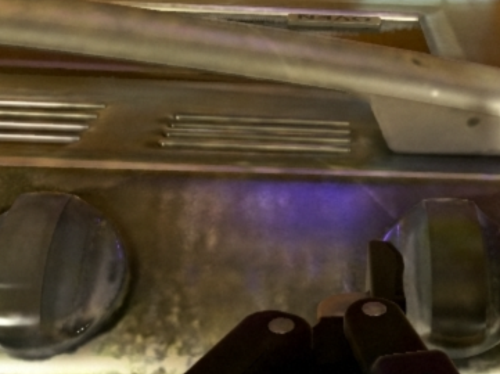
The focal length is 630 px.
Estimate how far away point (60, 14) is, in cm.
21.9
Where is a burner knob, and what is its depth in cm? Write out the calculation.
Pixel: (35, 290)
Opposite edges: (58, 192), (58, 354)
Span in the image = 354 - 192 = 162 px
True span ≈ 4.9 cm
Depth = focal length · true span / span in the image = 630 · 4.9 / 162 = 19.1 cm
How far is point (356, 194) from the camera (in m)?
0.207
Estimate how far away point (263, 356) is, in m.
0.108
